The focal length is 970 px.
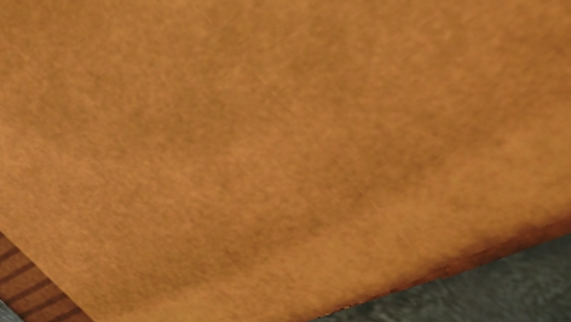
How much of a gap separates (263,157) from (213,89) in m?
0.021

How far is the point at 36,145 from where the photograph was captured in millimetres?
272

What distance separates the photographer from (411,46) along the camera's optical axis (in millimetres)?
200

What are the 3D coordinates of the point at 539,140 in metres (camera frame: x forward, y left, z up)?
(0.201, -0.053, 0.004)

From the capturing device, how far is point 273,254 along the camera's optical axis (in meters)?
0.259

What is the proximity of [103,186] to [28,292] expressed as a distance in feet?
0.231

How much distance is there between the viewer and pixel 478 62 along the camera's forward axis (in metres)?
0.195

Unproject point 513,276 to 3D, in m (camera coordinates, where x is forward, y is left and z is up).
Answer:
(0.241, -0.058, -0.029)

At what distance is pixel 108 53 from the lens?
0.238 m

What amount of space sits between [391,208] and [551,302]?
4.9cm

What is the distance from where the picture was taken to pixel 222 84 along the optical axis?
229 mm

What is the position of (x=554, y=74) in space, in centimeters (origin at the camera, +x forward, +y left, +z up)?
(19.0, -5.3, 1.7)

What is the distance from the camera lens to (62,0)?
0.767 feet

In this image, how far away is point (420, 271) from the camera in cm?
24.0

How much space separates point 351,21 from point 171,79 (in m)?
0.053

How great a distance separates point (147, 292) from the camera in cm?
29.4

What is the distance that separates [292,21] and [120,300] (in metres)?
0.130

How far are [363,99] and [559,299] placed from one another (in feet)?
0.245
